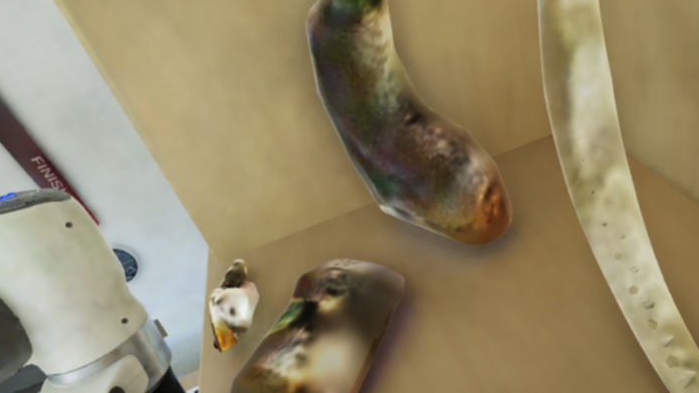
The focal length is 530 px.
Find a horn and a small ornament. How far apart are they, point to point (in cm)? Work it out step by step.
Horn: pixel (468, 189), depth ≈ 22.0 cm
Small ornament: pixel (226, 301), depth ≈ 23.6 cm
Difference across the image ≈ 11.6 cm
Depth difference = 23.6 - 22.0 = 1.6 cm
Straight-line distance = √(difference across the image² + depth difference²) = √(11.6² + 1.6²) = 11.7 cm
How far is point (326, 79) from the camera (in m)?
0.22
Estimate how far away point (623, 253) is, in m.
0.17
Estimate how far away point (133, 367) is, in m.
0.41
